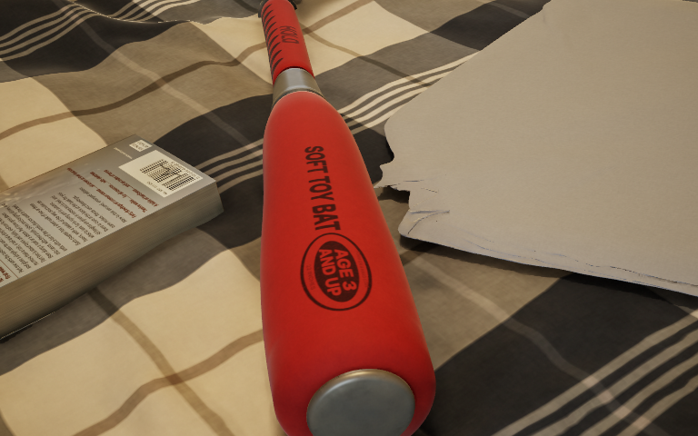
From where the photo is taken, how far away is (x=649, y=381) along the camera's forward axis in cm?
41.0

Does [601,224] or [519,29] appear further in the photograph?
[519,29]

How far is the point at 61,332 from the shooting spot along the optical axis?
48.6 cm

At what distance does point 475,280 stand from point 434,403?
91 millimetres

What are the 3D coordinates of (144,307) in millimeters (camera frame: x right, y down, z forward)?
(-113, 50, 486)

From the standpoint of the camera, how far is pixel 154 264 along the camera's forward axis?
0.522 metres

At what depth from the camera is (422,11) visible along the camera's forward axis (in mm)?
815

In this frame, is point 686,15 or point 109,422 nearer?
point 109,422

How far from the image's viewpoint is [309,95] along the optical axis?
0.594 metres

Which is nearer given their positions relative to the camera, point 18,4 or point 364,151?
point 364,151

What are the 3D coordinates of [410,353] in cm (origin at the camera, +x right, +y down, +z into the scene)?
(2.6, 5.7, 36.8)

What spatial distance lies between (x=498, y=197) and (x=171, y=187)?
20.4cm

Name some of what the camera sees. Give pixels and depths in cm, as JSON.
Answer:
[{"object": "small rectangular box", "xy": [75, 234], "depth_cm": 51.7}, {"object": "red bat", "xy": [339, 318], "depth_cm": 37.5}]

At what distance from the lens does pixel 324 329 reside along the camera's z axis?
1.221 ft

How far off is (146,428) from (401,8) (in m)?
0.527

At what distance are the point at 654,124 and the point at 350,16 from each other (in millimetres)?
320

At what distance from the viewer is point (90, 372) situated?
17.68 inches

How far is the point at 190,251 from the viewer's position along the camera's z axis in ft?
1.720
